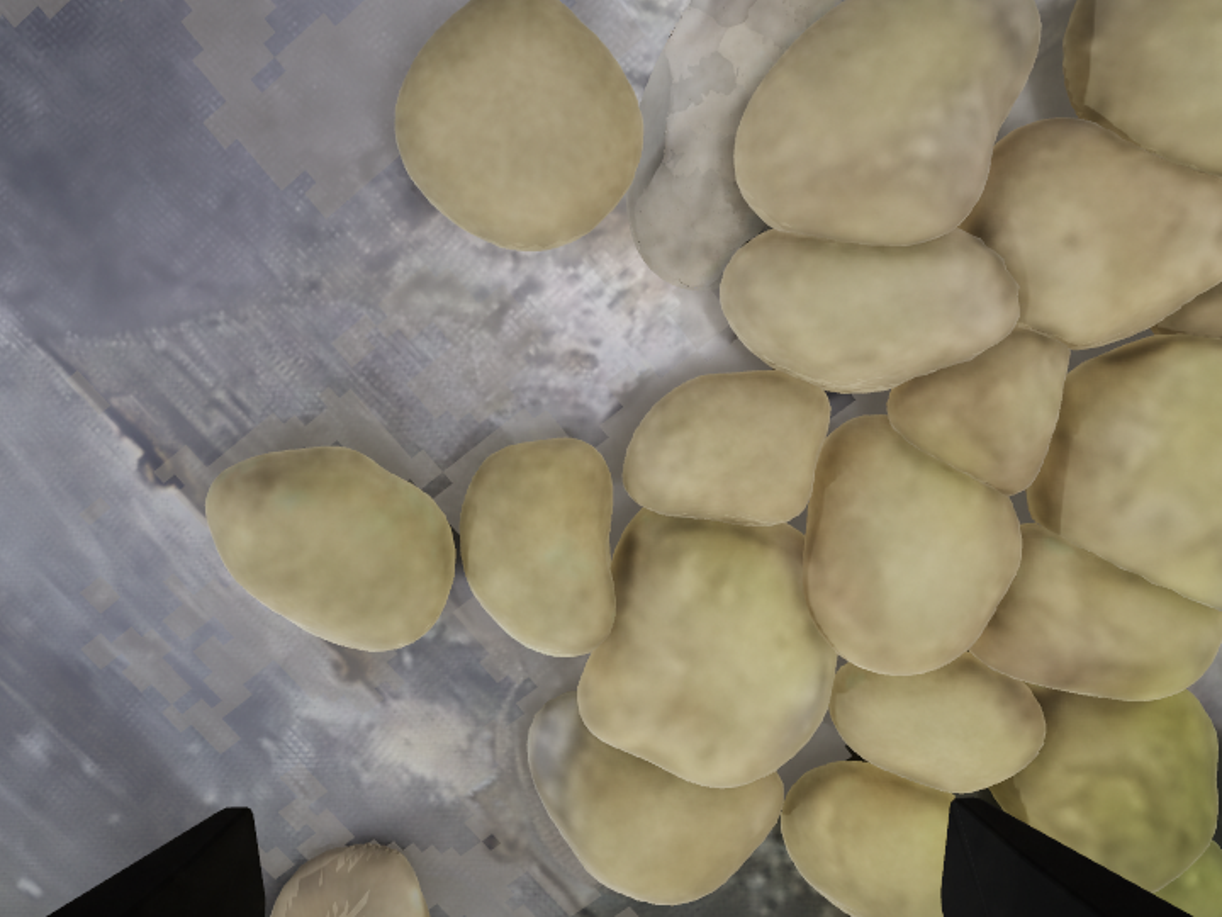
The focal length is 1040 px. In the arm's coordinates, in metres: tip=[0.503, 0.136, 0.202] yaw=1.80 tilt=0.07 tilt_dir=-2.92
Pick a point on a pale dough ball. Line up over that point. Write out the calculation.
Pale dough ball: at (498, 92)
Going straight down, the gripper lands at: (588, 401)
Gap right in the picture ≈ -0.022 m
Gap up in the picture ≈ 0.089 m
Picture right, in the arm's axes = (cos(yaw), sin(yaw)) = (cos(1.80), sin(1.80)) = (-0.227, 0.974)
Picture up, in the arm's axes = (-sin(yaw), cos(yaw)) = (-0.974, -0.227)
Move = gap right × picture right + gap up × picture up = -0.022 × (-0.227, 0.974) + 0.089 × (-0.974, -0.227) = (-0.082, -0.042) m
New position = tip + move = (0.503, 0.136) + (-0.082, -0.042) = (0.421, 0.094) m
Distance to move = √((-0.082)² + (-0.042)²) = 0.092 m
Lined up already (within 0.02 m)? 0.092 ≥ 0.02, so no
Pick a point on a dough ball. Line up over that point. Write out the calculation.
Dough ball: at (896, 542)
Going straight down, the gripper lands at: (588, 401)
Gap right in the picture ≈ 0.083 m
Gap up in the picture ≈ -0.031 m
Picture right, in the arm's axes = (cos(yaw), sin(yaw)) = (cos(1.80), sin(1.80)) = (-0.227, 0.974)
Picture up, in the arm's axes = (-sin(yaw), cos(yaw)) = (-0.974, -0.227)
Move = gap right × picture right + gap up × picture up = 0.083 × (-0.227, 0.974) + (-0.031) × (-0.974, -0.227) = (0.011, 0.088) m
New position = tip + move = (0.503, 0.136) + (0.011, 0.088) = (0.514, 0.224) m
Distance to move = √(0.011² + 0.088²) = 0.089 m
Lined up already (within 0.02 m)? 0.089 ≥ 0.02, so no
